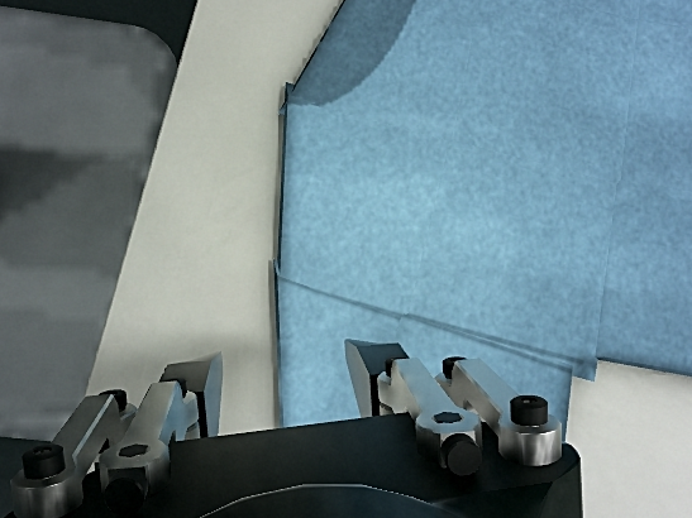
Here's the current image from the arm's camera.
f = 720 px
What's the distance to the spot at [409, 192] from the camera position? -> Around 279 mm
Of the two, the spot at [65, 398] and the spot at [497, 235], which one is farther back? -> The spot at [65, 398]
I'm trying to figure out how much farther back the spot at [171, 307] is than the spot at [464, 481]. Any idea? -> Around 153 mm
